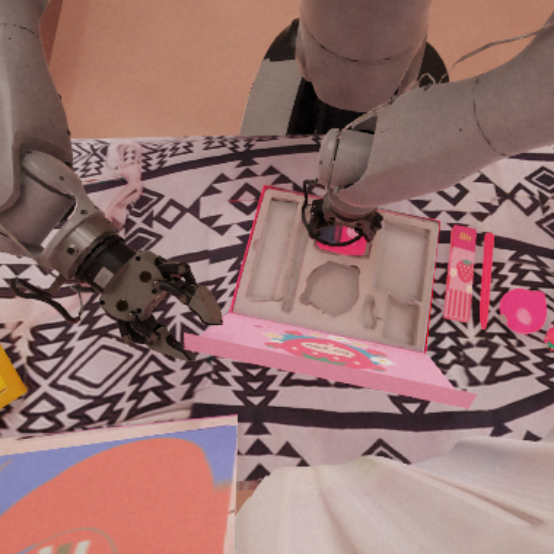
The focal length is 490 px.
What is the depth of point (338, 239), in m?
0.84
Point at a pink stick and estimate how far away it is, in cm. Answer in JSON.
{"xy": [487, 254], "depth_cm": 89.2}
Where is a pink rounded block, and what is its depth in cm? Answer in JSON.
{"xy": [522, 309], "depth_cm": 84.6}
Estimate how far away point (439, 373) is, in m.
0.66
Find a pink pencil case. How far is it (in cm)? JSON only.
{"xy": [462, 247], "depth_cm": 89.2}
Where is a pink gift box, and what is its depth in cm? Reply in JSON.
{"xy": [267, 317], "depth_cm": 78.2}
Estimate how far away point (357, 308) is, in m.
0.80
